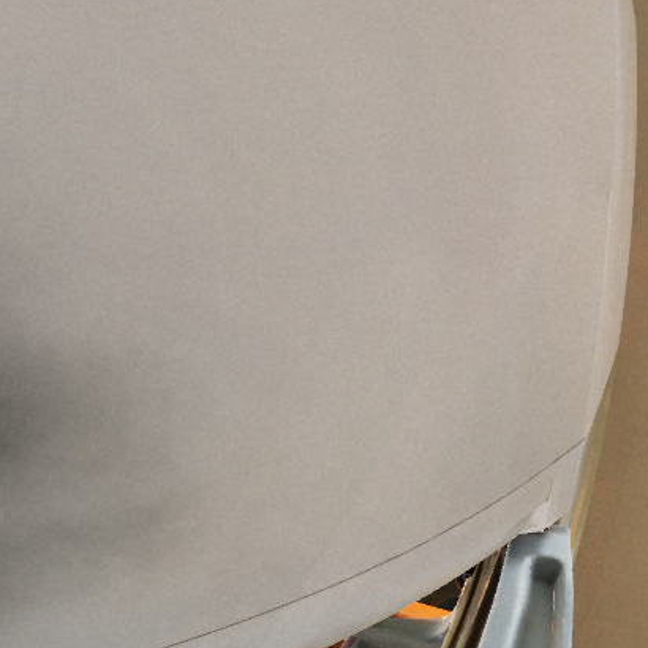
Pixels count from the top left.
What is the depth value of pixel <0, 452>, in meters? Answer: Roughly 0.212 meters
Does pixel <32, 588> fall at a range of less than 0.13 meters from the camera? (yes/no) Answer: No
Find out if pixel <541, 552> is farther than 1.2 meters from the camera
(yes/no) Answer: No
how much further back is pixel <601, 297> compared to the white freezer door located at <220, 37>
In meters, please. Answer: Roughly 0.281 meters
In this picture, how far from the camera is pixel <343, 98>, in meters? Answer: Roughly 0.278 meters
